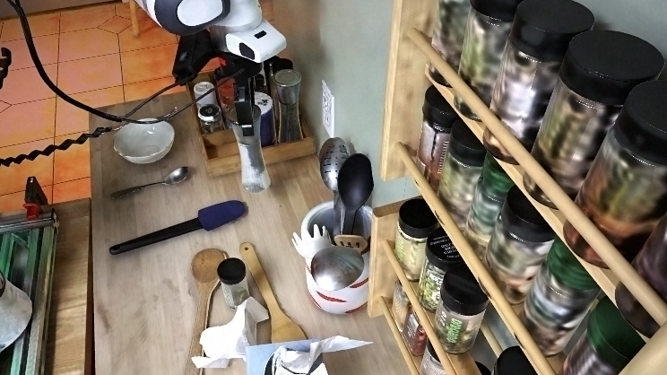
Report the depth value at the wooden spice shelf at (385, 280).
=> 28.2 inches
is the spatula at (218, 213) behind the spot at pixel (333, 297) depth-wise
=> yes
From the camera, how far is the wooden spoon at (200, 269)?
=> 41.7 inches
In this picture, how far from the camera is the crumpled white tissue at (219, 350)?
=> 36.7 inches
How distant is the spatula at (218, 213) from the spot at pixel (613, 216)?
=> 37.6 inches
the spot at pixel (290, 178) further than 100 inches from cam
=> no
is the spot at pixel (635, 366) more distant from the lens than the spot at pixel (585, 155)
=> no
